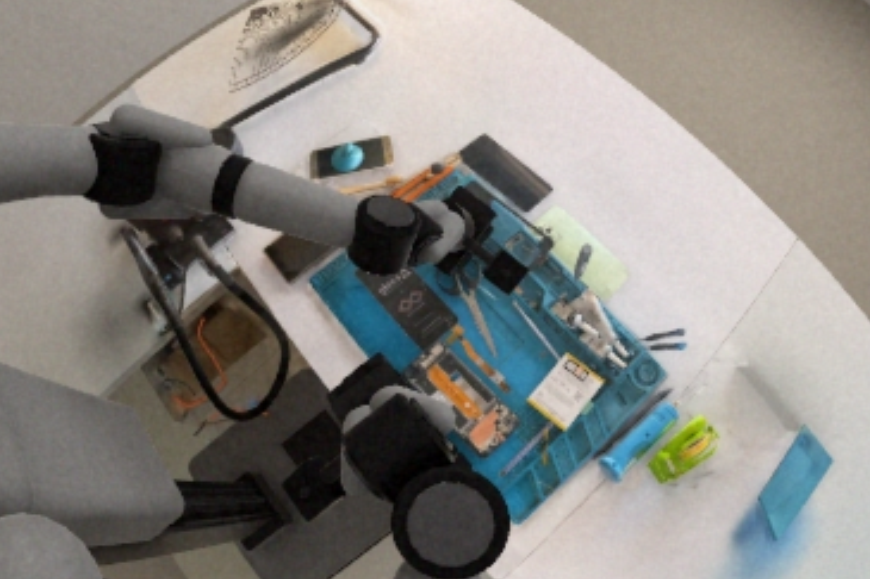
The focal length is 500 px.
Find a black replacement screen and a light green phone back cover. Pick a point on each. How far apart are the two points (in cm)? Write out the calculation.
Black replacement screen: pixel (399, 299), depth ≈ 71.4 cm
Light green phone back cover: pixel (613, 270), depth ≈ 73.7 cm
Offset in the image plane ≈ 32.1 cm
Depth offset = 73.7 − 71.4 = 2.3 cm
Distance = √(offset in the image plane² + depth offset²) = √(32.1² + 2.3²) = 32.2 cm
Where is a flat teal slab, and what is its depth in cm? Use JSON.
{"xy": [802, 482], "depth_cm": 61.3}
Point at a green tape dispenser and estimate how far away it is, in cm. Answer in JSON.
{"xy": [663, 465], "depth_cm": 60.9}
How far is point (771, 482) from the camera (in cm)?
61.6
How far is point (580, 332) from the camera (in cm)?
69.8
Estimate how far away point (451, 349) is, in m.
0.69
